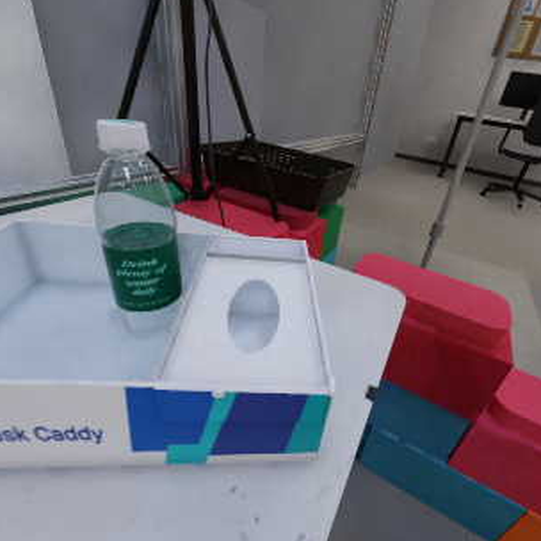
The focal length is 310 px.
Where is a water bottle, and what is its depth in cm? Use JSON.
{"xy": [143, 210], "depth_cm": 23.9}
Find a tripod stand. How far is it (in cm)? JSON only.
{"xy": [187, 8], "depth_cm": 56.3}
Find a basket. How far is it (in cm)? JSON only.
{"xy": [321, 184], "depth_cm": 75.6}
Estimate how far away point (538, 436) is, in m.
0.522
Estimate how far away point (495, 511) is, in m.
0.604
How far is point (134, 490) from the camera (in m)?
0.195
